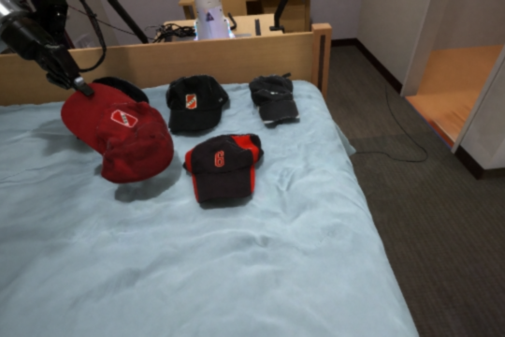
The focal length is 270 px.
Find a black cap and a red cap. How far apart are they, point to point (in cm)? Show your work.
Black cap: pixel (189, 102), depth ≈ 87.8 cm
Red cap: pixel (126, 142), depth ≈ 60.3 cm
Gap across the image ≈ 16.5 cm
Depth gap = 87.8 − 60.3 = 27.5 cm
Total distance = √(gap across the image² + depth gap²) = √(16.5² + 27.5²) = 32.1 cm
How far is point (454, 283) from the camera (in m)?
1.251
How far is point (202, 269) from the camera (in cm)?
50.9
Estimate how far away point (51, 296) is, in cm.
48.5
